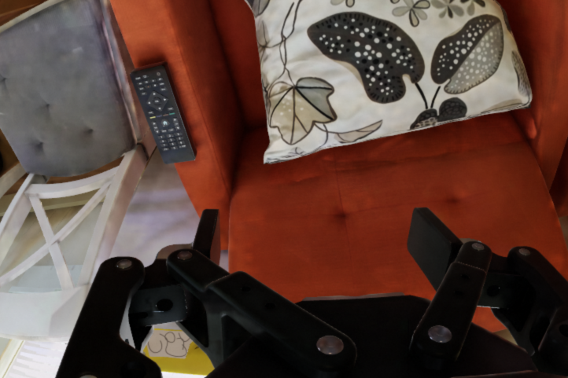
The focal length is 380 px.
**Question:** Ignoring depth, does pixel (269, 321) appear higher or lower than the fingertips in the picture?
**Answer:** Lower.

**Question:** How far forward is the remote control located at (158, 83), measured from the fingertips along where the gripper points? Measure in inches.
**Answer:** 14.1 in.

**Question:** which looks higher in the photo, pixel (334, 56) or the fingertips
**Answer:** Pixel (334, 56).

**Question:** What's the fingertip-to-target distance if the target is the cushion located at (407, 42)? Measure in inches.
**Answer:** 14.9 in.

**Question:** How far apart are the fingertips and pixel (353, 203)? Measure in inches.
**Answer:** 17.1 in.

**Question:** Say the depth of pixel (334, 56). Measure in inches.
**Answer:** 18.7 in.

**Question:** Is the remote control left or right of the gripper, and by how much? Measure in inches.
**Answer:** 6.3 in left.

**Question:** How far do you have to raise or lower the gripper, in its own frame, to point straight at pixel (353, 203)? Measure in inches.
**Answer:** 6.2 in down.

